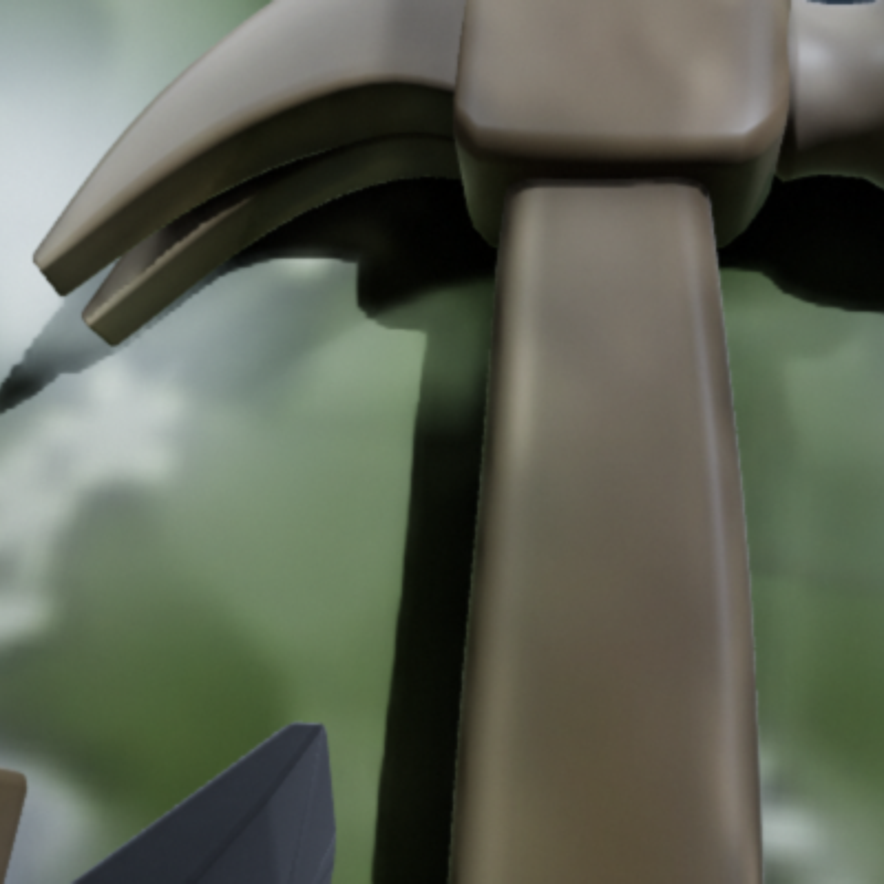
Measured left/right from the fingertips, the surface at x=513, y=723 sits 1.4 cm to the left.
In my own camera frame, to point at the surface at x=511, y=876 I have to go down.
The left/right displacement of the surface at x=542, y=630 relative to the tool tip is 1.2 cm to the left.
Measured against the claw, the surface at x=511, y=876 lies left.
